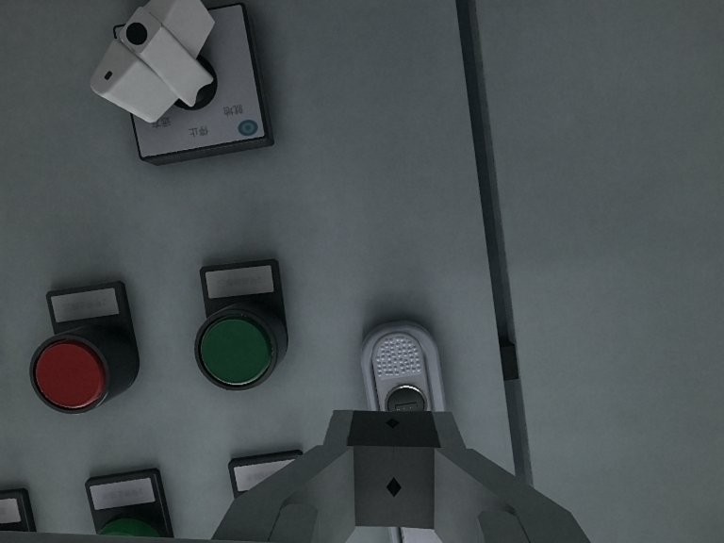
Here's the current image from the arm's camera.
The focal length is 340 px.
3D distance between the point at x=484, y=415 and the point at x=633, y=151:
0.119 m
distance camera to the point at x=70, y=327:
0.138 m
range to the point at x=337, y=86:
0.131 m
